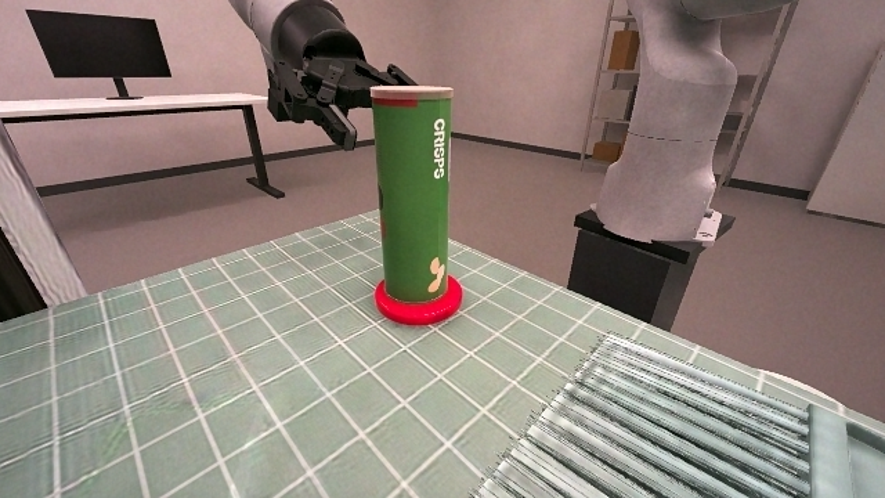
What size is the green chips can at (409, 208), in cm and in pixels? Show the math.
True span ≈ 19.1 cm
Edges: (408, 304), (412, 99)
Span in pixels = √((412 − 408)² + (304 − 99)²) = 205 px
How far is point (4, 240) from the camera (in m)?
0.427
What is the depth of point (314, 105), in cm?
30.4
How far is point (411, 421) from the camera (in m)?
0.263
